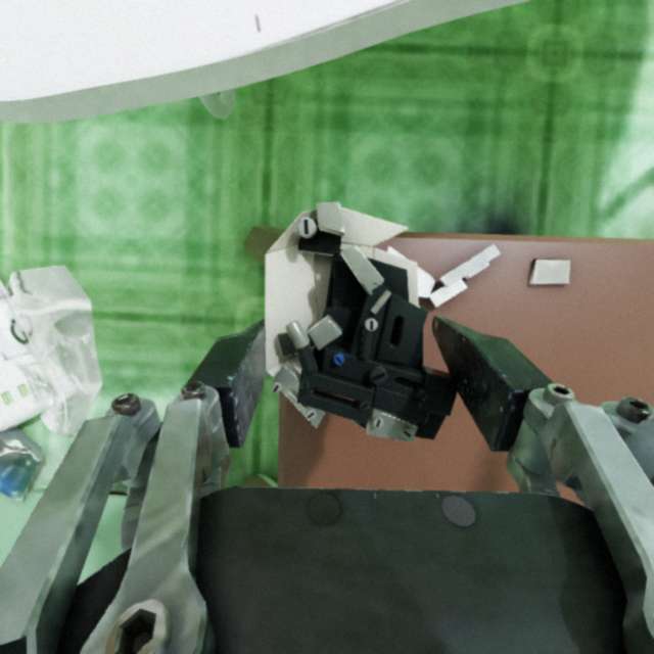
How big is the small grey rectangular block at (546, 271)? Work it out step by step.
Actual size: about 2.3 cm
Edges: (531, 271), (569, 271)
Apparent size = 569 - 531 = 38 px
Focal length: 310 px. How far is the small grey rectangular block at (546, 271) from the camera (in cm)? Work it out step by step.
Depth = focal length * actual size / apparent size = 310 * 2.3 / 38 = 18.8 cm
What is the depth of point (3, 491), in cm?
35.4
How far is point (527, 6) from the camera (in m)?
0.339
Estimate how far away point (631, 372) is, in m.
0.197
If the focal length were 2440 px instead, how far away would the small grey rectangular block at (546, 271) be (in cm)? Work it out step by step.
Depth = focal length * actual size / apparent size = 2440 * 2.3 / 38 = 147.7 cm
